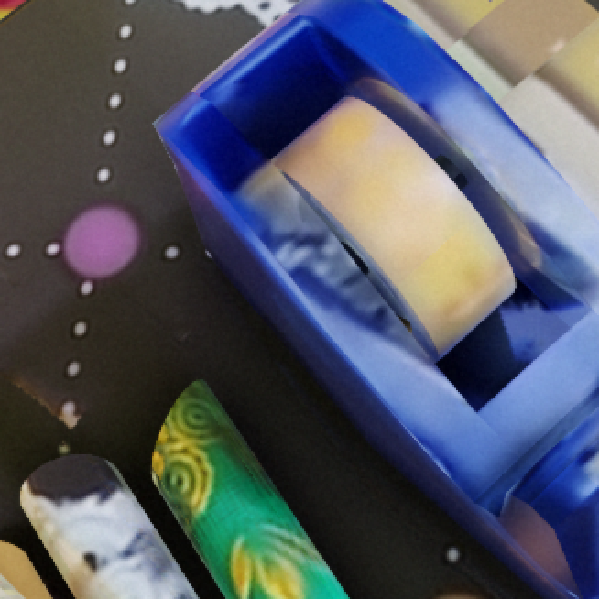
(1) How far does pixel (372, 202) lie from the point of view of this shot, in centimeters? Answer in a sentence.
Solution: The depth of pixel (372, 202) is 20.1 cm.
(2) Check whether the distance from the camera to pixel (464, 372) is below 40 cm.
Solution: Yes.
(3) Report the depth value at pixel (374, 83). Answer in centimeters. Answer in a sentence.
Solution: The distance from the camera to pixel (374, 83) comes out to 21.8 cm.
